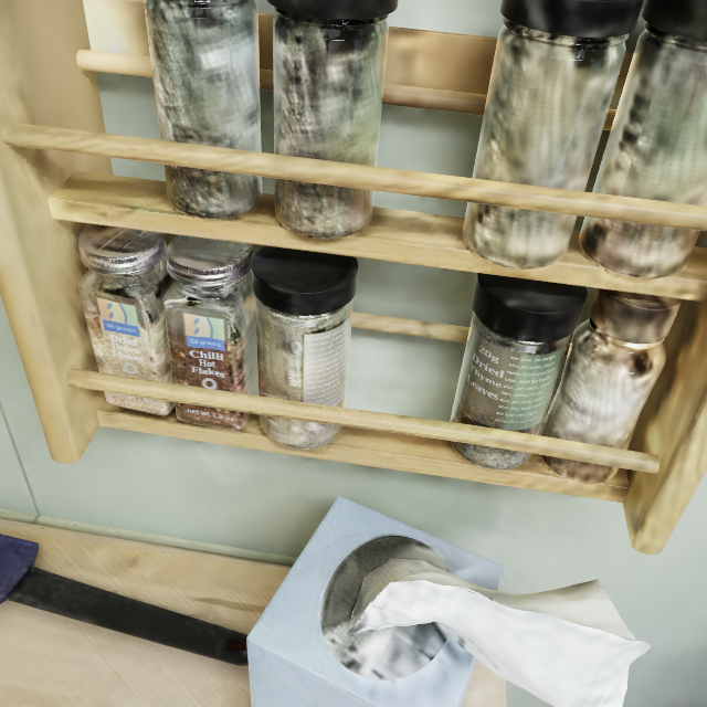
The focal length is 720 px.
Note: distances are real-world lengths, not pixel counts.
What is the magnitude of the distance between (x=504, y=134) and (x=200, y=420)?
221 millimetres

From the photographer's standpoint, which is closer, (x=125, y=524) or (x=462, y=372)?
(x=462, y=372)

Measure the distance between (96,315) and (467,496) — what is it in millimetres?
280

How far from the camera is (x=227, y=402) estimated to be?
355mm

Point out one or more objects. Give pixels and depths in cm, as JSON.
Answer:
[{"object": "blue tissue box", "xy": [388, 665], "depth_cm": 36.7}, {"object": "white tissue", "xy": [580, 664], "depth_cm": 31.1}]

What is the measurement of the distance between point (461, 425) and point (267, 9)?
21.1cm

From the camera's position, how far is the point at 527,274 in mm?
308

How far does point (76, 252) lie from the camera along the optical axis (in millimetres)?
354

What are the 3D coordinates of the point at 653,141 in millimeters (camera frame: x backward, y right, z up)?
(-262, 110, 78)

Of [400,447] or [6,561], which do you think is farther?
[6,561]

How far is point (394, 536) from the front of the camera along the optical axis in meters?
0.431

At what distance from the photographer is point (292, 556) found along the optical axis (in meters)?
0.578

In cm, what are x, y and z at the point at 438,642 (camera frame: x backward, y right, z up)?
(-37.9, 4.5, -15.3)

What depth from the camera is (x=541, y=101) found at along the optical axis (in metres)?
0.251

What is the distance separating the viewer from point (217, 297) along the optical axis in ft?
1.128

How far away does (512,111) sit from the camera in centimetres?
25.9

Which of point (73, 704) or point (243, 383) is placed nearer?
point (243, 383)

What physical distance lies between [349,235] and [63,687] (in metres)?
0.380
